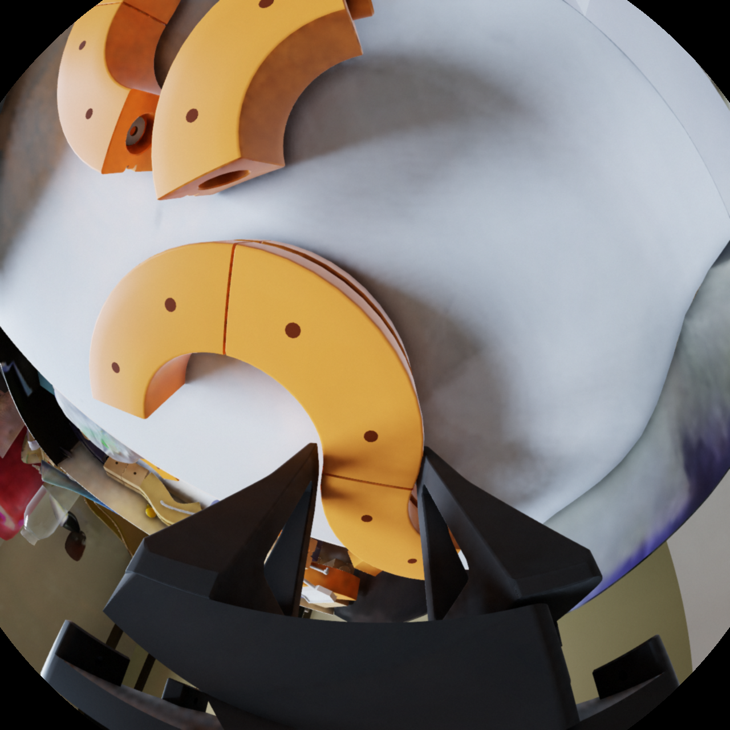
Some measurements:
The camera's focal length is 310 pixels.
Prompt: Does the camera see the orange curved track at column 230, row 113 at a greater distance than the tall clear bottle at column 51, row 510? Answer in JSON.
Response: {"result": false}

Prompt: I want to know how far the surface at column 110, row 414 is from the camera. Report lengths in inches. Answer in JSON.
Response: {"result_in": 5.5}

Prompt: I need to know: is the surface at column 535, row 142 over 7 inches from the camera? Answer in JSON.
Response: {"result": false}

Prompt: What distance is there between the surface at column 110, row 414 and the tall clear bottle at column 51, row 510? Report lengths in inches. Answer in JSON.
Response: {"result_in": 24.5}

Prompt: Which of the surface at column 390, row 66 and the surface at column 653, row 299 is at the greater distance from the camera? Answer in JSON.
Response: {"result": "surface at column 653, row 299"}

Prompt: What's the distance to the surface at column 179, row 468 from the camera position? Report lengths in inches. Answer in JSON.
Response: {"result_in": 6.0}

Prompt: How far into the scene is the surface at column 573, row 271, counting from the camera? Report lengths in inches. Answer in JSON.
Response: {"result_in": 4.2}

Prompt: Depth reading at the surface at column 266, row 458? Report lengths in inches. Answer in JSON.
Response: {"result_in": 5.7}

